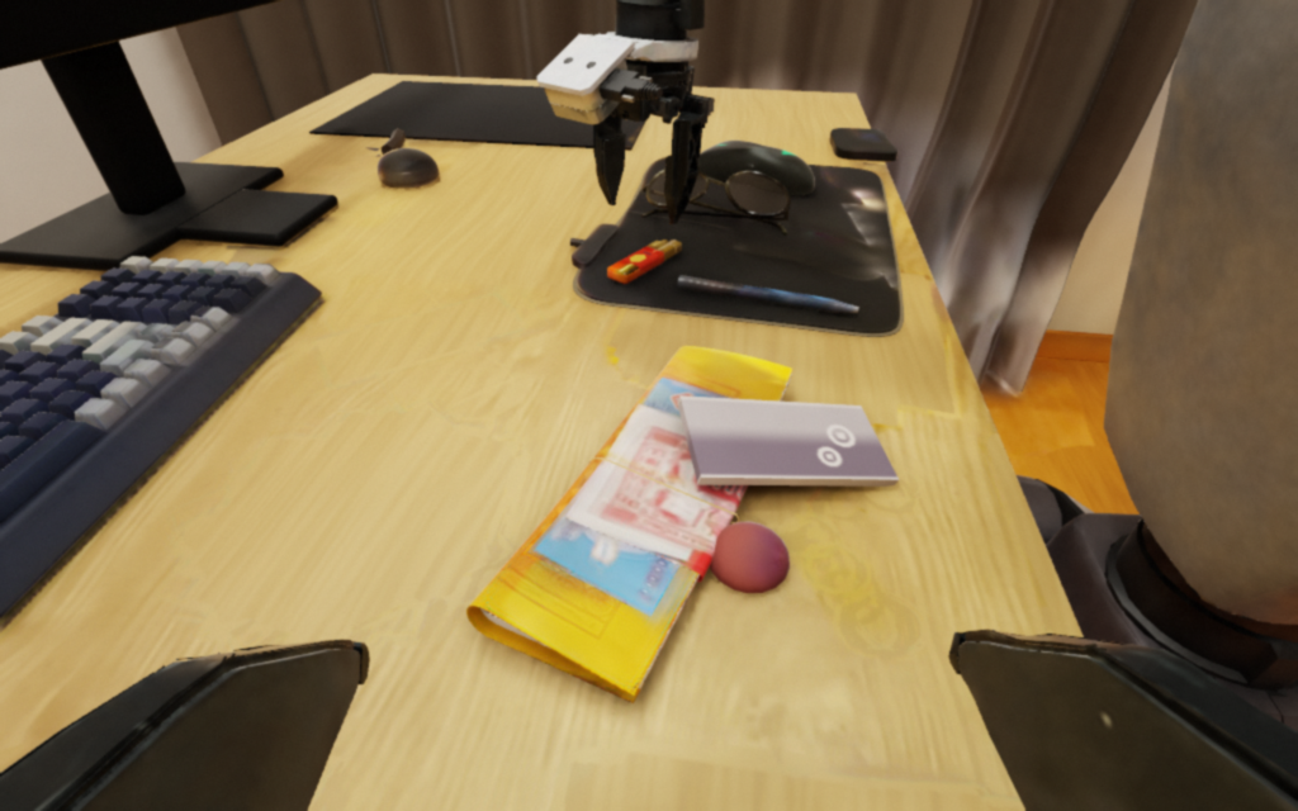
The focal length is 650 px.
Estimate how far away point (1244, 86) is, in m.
0.203
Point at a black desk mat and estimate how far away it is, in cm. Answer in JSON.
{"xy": [487, 109], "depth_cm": 91.2}
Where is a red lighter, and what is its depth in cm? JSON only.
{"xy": [655, 251], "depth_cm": 53.9}
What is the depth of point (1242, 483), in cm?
23.1
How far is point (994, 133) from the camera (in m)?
1.251
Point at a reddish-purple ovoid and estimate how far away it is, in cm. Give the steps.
Pixel: (754, 551)
Opposite edges: (715, 549), (789, 567)
Size in pixels = √((789 - 715)² + (567 - 549)²) = 76 px
Actual size ≈ 3.5 cm
Depth = focal length × actual size / size in pixels = 650 × 3.5 / 76 = 29.9 cm
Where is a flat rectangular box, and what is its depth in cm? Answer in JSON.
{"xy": [738, 453], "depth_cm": 33.5}
